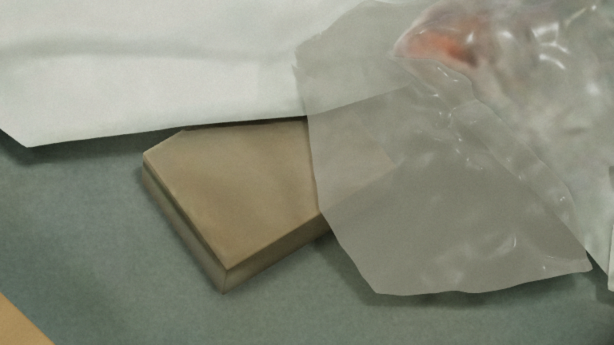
* **the point at column 537, row 1 camera range:** 107.6 cm
* **Euclidean the point at column 39, row 20–the point at column 557, row 166:** 31.1 cm
* **the point at column 39, row 20 depth from viewpoint:** 111.3 cm
* **the point at column 338, row 317 depth value:** 109.8 cm
* **the point at column 603, row 78 z-depth:** 106.8 cm
